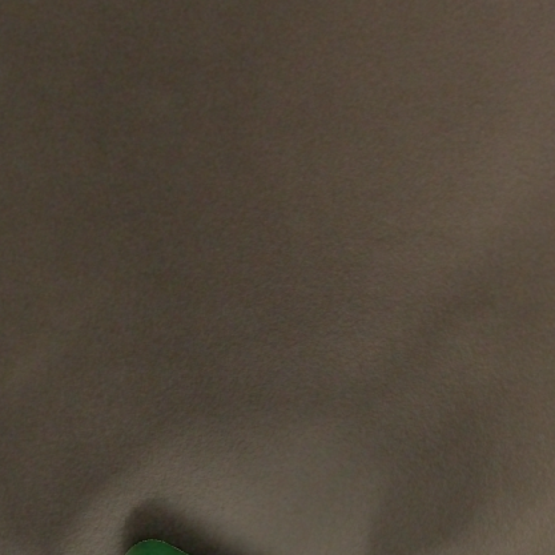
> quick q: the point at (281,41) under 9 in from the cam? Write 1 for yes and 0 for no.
1
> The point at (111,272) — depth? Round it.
~4 in.
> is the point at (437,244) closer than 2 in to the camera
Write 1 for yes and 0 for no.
0
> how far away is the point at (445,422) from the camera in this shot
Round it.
~5 in.
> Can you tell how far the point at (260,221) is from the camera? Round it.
~4 in.
